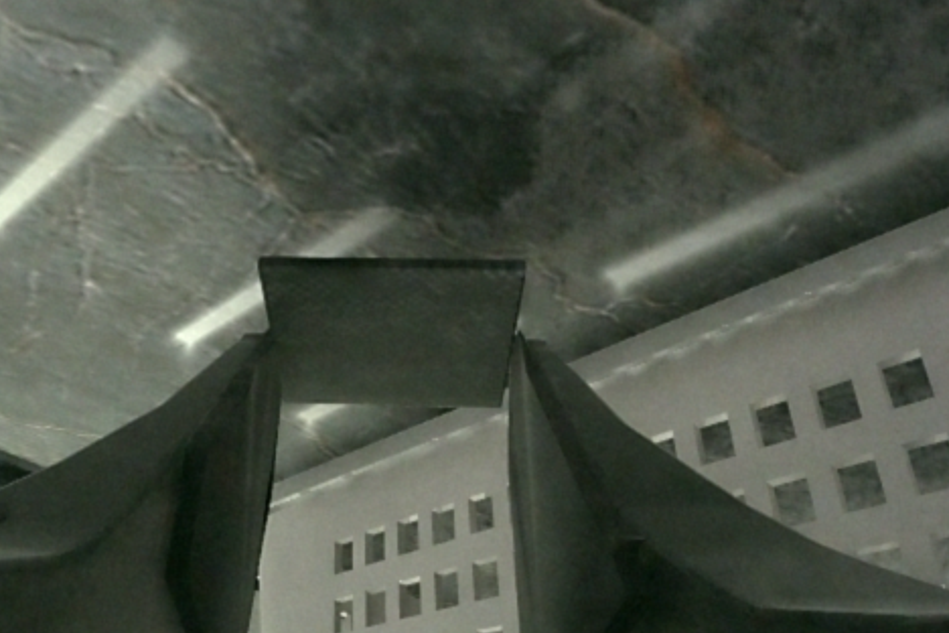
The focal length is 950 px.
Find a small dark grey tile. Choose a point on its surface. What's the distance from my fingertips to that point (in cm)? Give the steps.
Where the fingertips would meet: pixel (392, 326), depth: about 14.2 cm
Small dark grey tile: pixel (372, 327), depth: about 13.9 cm
Forward = object depth - fingertip depth = 13.9 - 14.2 = -0.3 cm
Right of the fingertips: about -0.3 cm
Down from the fingertips: about 0.0 cm
Total distance = sqrt(forward^2 + right^2 + down^2) = sqrt((-0.3)^2 + (-0.3)^2 + 0.0^2) = 0.4 cm
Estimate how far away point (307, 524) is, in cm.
24.0
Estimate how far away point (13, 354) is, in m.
0.196
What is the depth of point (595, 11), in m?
0.117
